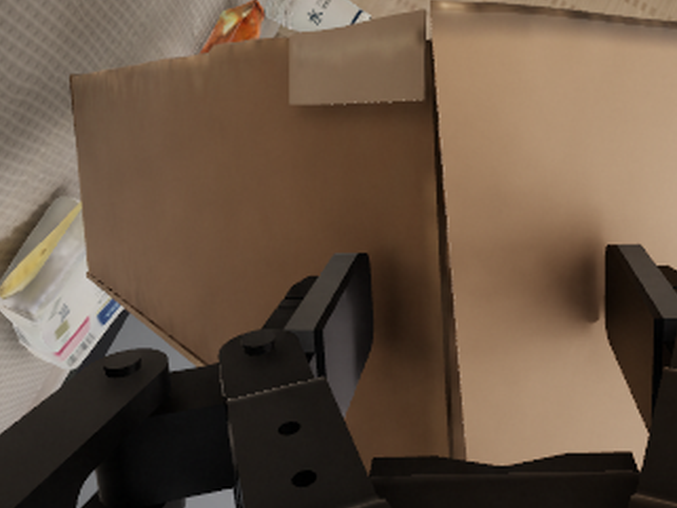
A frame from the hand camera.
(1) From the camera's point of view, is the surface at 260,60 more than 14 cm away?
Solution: yes
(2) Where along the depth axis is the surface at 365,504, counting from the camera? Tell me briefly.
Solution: Roughly 7.0 cm from the viewpoint.
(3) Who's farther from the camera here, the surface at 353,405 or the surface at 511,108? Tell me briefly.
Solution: The surface at 353,405.
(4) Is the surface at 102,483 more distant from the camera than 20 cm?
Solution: no
